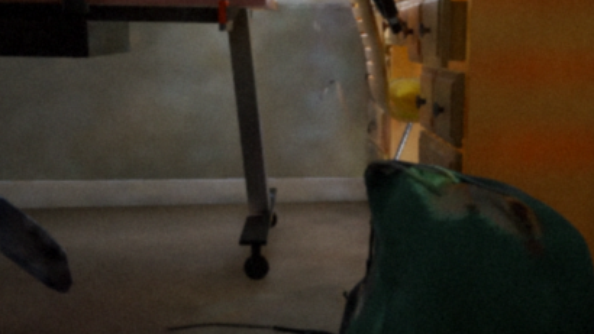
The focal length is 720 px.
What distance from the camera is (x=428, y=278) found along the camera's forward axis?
41.04 inches

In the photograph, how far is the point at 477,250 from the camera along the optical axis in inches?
39.47

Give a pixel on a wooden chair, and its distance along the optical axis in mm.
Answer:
[378,94], 1824 mm

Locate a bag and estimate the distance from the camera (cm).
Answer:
[491,314], 98.0 cm

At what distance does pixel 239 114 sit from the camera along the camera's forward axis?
1980 millimetres

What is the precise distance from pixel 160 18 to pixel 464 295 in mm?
1256

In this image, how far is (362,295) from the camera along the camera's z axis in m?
1.228

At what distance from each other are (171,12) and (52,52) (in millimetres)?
323

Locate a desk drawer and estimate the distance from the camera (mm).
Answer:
(439, 28), 1335 mm

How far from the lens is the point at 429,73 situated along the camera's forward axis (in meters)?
1.587

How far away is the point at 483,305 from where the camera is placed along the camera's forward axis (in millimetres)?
984

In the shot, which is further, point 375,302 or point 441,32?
point 441,32

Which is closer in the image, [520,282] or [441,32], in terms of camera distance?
[520,282]

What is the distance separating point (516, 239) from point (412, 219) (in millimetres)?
166

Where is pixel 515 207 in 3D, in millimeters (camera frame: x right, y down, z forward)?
(323, 60, 1050)

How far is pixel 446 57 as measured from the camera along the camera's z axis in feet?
4.373

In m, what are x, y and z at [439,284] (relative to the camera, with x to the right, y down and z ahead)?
(0.205, 0.168, 1.024)

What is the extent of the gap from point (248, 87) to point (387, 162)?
0.849m

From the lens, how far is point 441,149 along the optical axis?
1.479 m

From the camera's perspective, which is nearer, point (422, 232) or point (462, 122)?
point (422, 232)
